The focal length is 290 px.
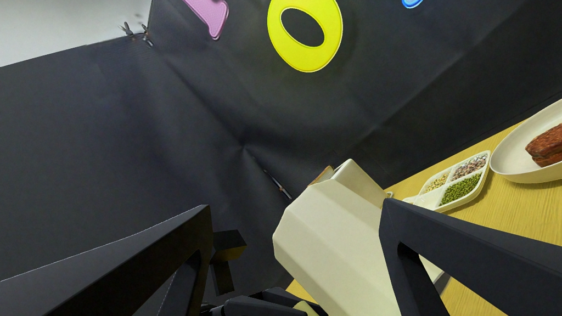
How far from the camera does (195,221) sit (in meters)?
0.077

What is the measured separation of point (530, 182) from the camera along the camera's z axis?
0.414 metres

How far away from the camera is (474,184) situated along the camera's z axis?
0.527 m

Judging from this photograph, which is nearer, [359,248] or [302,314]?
[359,248]

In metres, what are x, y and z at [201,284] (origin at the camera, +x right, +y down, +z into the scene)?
(-0.023, 0.036, 0.083)

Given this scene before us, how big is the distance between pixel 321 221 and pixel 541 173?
369 millimetres

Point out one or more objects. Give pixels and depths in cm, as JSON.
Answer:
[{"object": "reddish-brown steak", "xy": [552, 141], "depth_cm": 41.3}, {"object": "white sectioned dish", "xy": [437, 196], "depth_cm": 61.8}]

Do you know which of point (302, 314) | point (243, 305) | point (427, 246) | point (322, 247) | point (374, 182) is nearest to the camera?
point (427, 246)

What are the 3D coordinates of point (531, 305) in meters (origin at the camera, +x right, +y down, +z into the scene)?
(0.034, 0.020, 0.040)

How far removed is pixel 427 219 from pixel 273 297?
0.844ft

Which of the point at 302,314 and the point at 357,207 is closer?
the point at 357,207

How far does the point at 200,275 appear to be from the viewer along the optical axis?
82mm

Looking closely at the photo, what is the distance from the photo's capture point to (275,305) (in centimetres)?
24.7

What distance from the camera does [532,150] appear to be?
0.440 meters

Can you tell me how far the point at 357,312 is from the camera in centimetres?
17.2

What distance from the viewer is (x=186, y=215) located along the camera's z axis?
7.7cm

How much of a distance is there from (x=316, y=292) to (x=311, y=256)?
2.6 cm

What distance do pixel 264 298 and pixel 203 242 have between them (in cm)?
24.1
